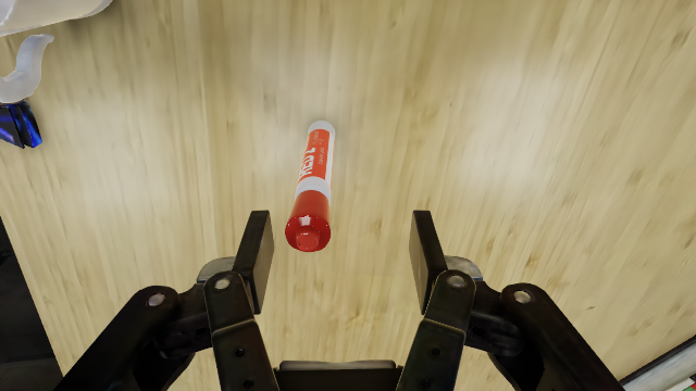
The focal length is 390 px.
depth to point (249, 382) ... 88mm
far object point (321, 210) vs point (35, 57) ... Point (35, 57)
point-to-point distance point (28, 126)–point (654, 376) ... 546mm
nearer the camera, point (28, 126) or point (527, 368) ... Point (527, 368)
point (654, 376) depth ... 366mm
